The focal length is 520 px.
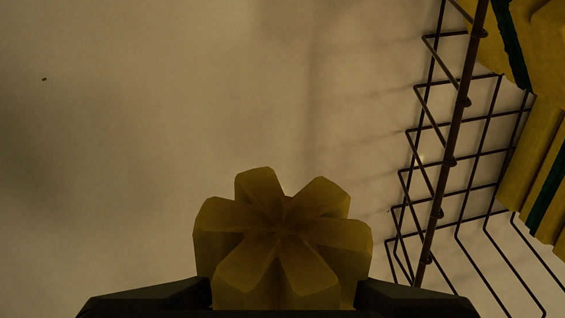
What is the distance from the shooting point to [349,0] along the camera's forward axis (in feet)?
0.90

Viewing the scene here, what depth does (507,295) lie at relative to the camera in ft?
1.65

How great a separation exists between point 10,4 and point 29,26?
11 millimetres

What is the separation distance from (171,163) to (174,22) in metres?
0.08

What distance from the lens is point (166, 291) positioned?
133 millimetres

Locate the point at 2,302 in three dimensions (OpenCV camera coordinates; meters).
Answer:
(-0.158, 0.081, 0.295)

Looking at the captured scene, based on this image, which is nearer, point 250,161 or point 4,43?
point 4,43

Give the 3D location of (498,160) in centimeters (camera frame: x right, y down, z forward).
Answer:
(16.2, 0.1, 39.0)

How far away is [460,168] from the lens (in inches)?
14.94

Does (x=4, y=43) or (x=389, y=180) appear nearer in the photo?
(x=4, y=43)

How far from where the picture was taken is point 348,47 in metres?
0.29

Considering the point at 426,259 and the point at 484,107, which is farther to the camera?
the point at 484,107

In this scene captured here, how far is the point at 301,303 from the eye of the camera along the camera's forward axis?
13.8cm

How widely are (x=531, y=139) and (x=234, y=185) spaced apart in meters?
0.28

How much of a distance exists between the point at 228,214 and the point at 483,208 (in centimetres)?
31.3

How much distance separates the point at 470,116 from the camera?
0.35 metres

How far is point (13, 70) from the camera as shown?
23.3cm

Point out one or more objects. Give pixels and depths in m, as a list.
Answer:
- black wire rack [477, 26]: 0.212 m
